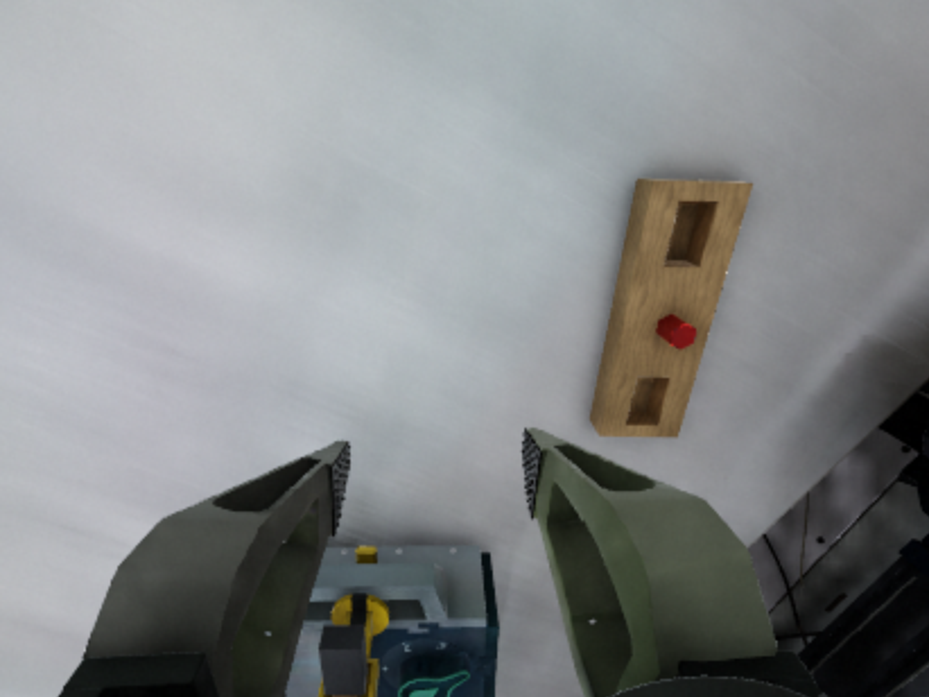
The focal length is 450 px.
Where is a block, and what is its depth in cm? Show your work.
Location: (690, 254)
Edge pixels: (643, 436), (695, 178)
Span in pixels = √((695 - 643)² + (436 - 178)²) = 263 px
Physical span ≈ 18.8 cm
Distance from the camera = focal length × physical span / span in pixels = 450 × 18.8 / 263 = 32.2 cm
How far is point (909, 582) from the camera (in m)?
0.43
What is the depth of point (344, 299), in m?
0.34
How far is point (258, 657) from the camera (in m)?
0.10
